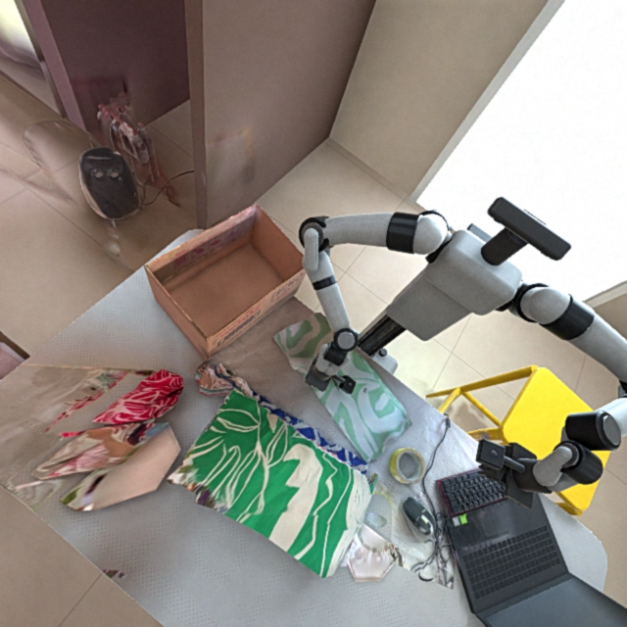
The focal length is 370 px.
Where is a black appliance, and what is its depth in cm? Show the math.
Position in the image: (97, 166)
Edge pixels: (83, 192), (132, 173)
Size in the image = √((132 − 83)² + (192 − 173)²) = 53 px
Actual size ≈ 26.5 cm
Distance from the camera = focal length × actual size / size in the image = 370 × 26.5 / 53 = 185.0 cm
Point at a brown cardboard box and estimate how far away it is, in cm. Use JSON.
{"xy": [235, 273], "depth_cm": 128.4}
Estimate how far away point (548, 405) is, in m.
1.344
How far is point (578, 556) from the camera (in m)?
1.193
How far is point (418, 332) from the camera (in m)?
1.188
